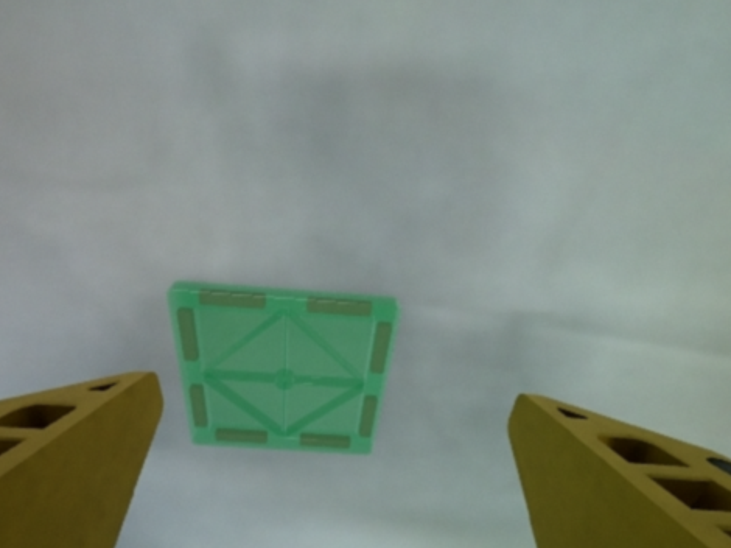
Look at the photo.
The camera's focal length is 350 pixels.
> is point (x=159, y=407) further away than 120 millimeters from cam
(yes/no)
No.
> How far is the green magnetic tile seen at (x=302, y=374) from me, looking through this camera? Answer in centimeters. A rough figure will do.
12
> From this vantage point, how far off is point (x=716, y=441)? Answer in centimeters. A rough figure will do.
16
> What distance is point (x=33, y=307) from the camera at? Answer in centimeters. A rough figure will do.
11
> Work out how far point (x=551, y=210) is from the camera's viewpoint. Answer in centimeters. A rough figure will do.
11
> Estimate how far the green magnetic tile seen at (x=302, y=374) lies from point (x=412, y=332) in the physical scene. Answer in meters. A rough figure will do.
0.04
